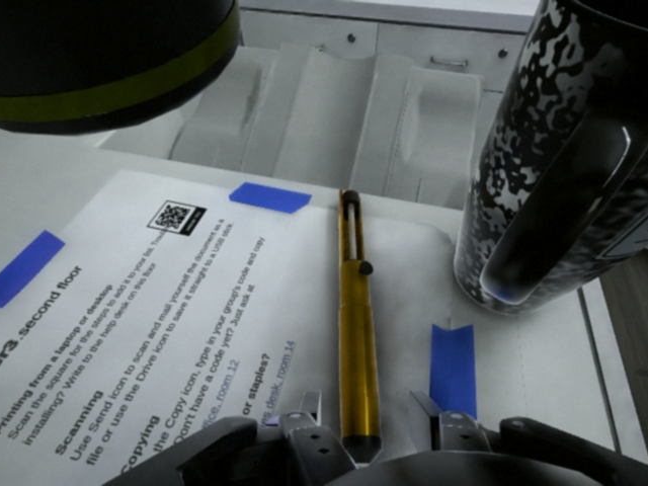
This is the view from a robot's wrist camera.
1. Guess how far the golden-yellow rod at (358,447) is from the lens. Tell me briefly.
Roughly 0.148 m.
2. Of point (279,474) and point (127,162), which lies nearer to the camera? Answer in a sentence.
Point (279,474) is nearer the lens.
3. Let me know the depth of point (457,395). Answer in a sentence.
Its depth is about 0.179 m.
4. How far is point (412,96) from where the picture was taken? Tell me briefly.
Roughly 0.399 m.
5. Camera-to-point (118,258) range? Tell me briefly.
Depth: 0.237 m.
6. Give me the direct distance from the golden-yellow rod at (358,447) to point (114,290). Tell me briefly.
Looks like 0.176 m.
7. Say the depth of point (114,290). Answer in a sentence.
It's about 0.222 m away.
